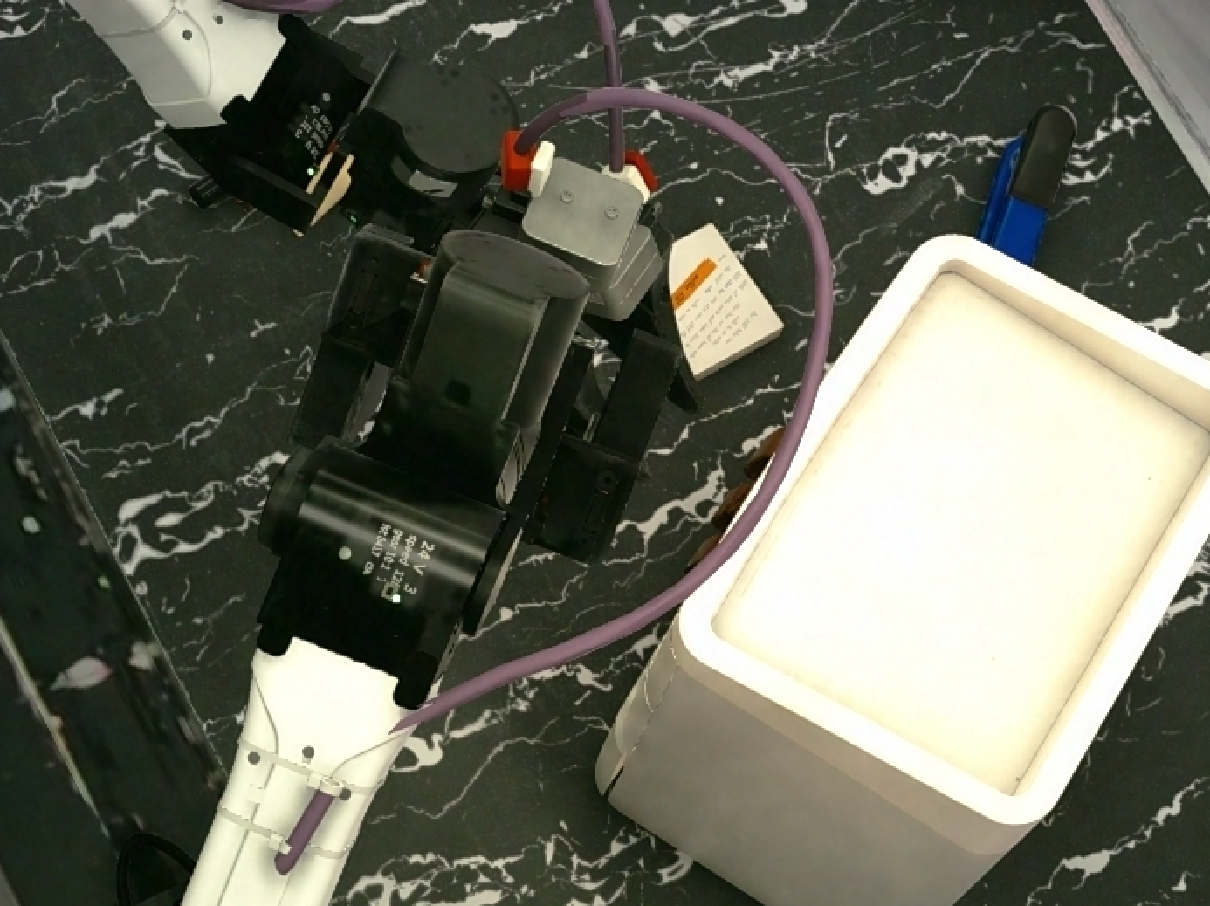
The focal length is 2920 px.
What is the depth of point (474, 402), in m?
1.058
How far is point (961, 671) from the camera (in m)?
1.397
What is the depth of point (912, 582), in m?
1.409
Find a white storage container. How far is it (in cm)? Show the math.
Location: (1095, 446)
Edge pixels: (749, 894), (1114, 312)
Span in the image = √((1114 − 749)² + (894 − 312)²) = 687 px
Actual span ≈ 36.8 cm
Depth = focal length × actual span ÷ span in the image = 2920 × 36.8 ÷ 687 = 156.4 cm
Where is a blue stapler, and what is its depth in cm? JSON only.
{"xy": [1024, 178], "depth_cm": 172.8}
